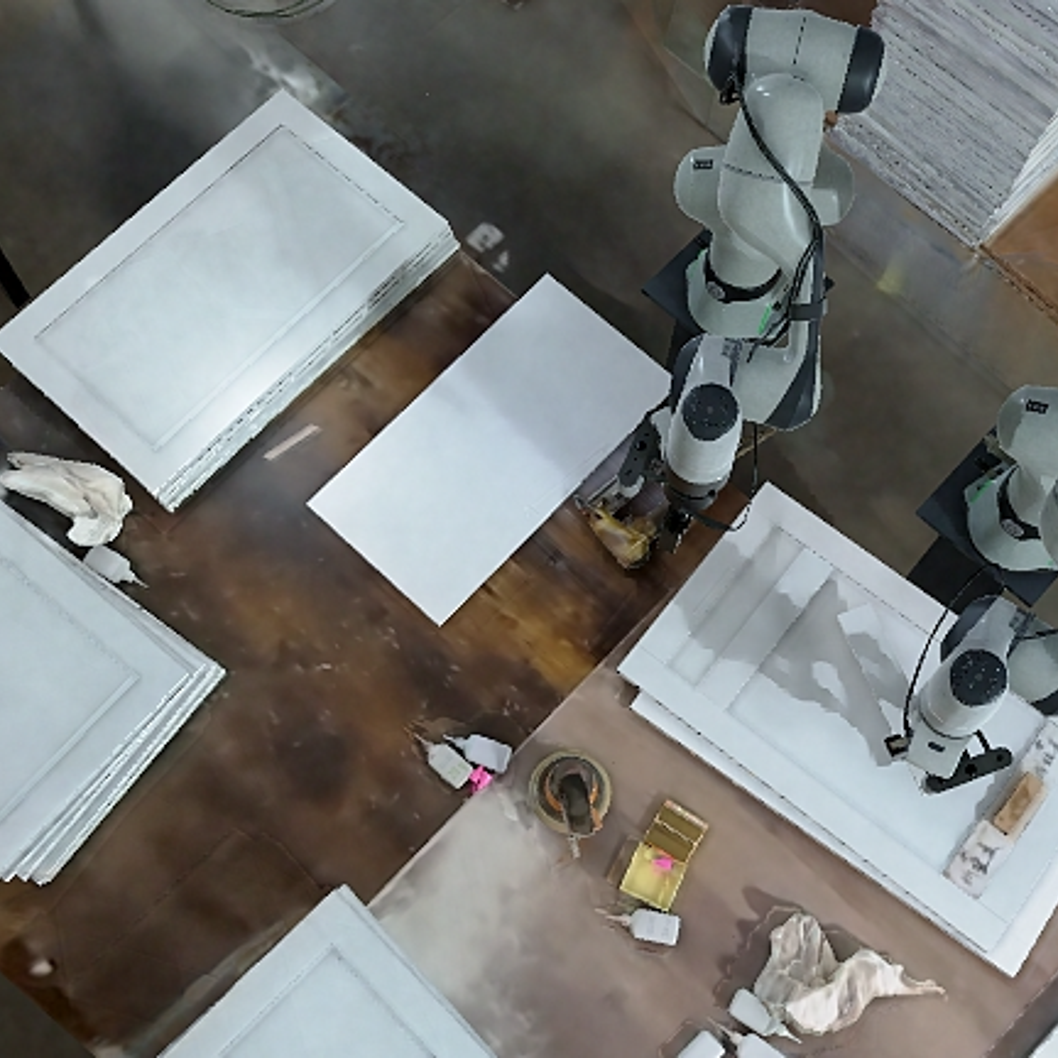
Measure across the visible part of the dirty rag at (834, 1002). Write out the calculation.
Real size ≈ 13.5 cm
Edges: (817, 1035), (864, 950)
Size in pixels = √((864 − 817)² + (1035 − 950)²) = 97 px
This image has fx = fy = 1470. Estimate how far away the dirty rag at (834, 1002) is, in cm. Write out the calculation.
Depth = focal length × real size ÷ size in pixels = 1470 × 13.5 ÷ 97 = 204.6 cm
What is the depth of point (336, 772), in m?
2.18
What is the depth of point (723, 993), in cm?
207.3
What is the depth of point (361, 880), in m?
2.13
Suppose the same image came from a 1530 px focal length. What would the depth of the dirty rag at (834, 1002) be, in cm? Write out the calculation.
Depth = focal length × real size ÷ size in pixels = 1530 × 13.5 ÷ 97 = 212.9 cm
